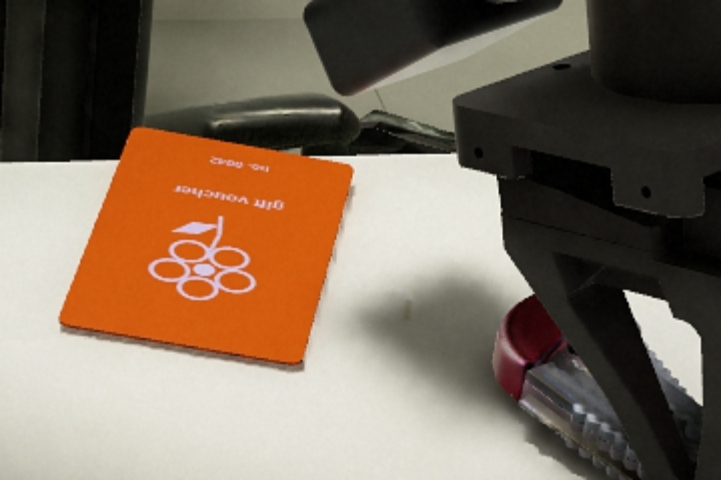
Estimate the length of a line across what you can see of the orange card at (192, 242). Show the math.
Real span ~ 5.5 cm
Edge pixels: (94, 225), (328, 267)
Span in pixels = sqrt((328 - 94)**2 + (267 - 225)**2) = 238 px
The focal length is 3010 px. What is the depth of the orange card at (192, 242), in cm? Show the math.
Depth = focal length * real span / span in pixels = 3010 * 5.5 / 238 = 69.6 cm
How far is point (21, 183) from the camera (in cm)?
71.4
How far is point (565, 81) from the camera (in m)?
0.610
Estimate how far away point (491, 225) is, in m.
0.734
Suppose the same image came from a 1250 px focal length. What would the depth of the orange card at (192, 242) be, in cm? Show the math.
Depth = focal length * real span / span in pixels = 1250 * 5.5 / 238 = 28.9 cm
